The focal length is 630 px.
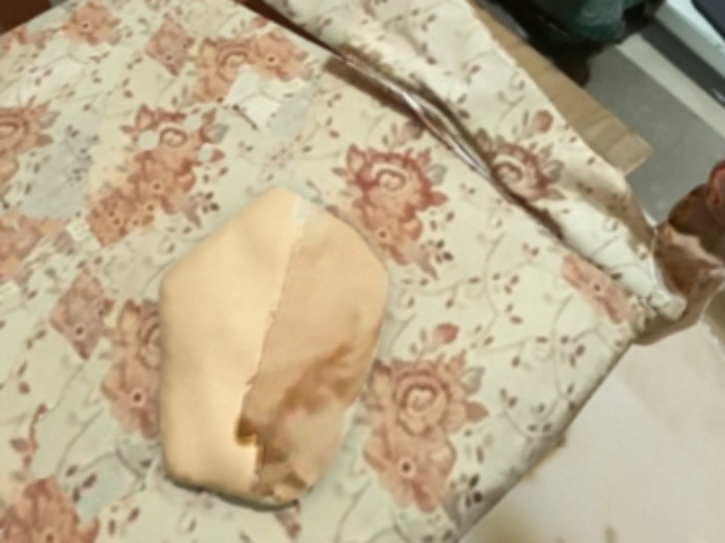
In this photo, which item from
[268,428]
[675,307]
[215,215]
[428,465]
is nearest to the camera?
[268,428]

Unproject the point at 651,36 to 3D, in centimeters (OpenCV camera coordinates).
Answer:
(62.4, -50.4, 124.4)

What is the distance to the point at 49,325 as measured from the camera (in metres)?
0.47

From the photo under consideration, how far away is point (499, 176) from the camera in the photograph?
543 millimetres

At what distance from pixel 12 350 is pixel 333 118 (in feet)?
0.96

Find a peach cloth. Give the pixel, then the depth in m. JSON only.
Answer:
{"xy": [303, 348], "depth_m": 0.449}

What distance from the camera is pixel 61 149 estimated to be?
0.52 metres

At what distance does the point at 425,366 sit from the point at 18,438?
0.901ft

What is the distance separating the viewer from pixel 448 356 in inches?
19.33

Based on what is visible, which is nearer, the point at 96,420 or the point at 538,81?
the point at 96,420

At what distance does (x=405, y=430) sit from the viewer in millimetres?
473

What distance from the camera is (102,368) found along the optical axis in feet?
1.53

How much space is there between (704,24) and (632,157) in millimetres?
844

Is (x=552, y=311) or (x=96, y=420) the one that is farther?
(x=552, y=311)

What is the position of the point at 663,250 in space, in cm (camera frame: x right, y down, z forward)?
(26.4, -1.9, 53.4)

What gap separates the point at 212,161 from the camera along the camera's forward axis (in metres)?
0.52

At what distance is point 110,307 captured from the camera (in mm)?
480

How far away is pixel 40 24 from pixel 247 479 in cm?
44.6
